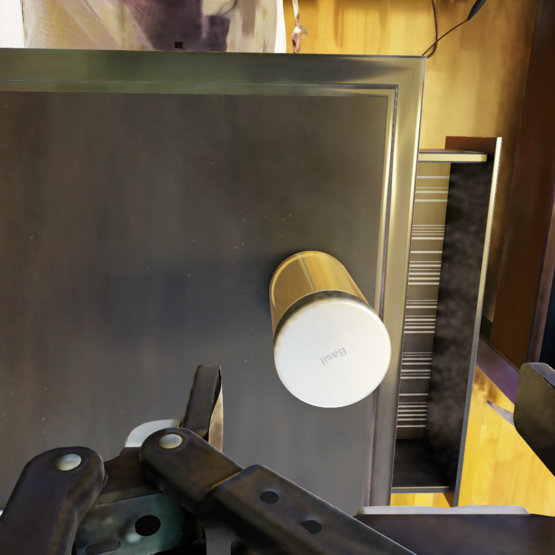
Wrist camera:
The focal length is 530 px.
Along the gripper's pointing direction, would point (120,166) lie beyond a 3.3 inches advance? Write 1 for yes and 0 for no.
1
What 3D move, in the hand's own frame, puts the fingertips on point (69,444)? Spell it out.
left by six inches, down by four inches, forward by five inches
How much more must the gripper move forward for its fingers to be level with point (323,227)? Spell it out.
five inches
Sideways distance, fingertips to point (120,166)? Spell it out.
left by four inches
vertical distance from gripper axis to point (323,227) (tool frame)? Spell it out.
up by one inch
